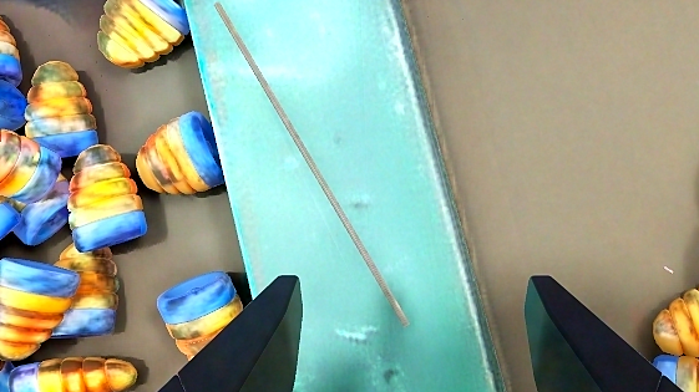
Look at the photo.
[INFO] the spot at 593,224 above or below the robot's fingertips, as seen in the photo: above
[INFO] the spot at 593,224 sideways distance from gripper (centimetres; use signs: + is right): 7.2
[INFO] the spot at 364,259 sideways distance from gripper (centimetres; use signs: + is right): -1.5
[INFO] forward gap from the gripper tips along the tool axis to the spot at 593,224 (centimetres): 9.1
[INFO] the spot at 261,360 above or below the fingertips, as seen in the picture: below
